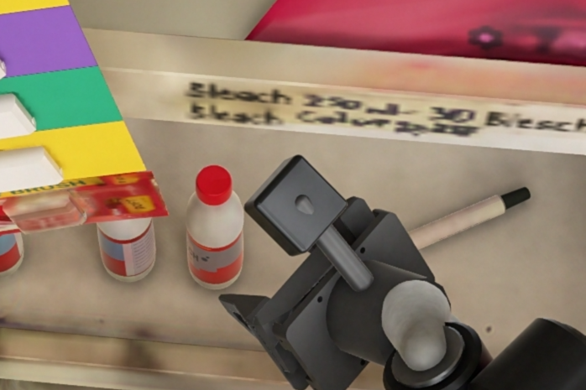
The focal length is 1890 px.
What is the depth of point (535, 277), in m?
1.39
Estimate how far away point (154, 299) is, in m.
1.39
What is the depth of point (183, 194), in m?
1.42
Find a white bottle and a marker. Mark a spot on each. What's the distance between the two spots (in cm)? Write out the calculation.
White bottle: at (208, 254), depth ≈ 132.6 cm
Marker: at (438, 226), depth ≈ 139.0 cm
Gap in the image plane ≈ 17.2 cm
Depth gap = 139.0 - 132.6 = 6.4 cm
Total distance = √(gap in the image plane² + depth gap²) = √(17.2² + 6.4²) = 18.4 cm
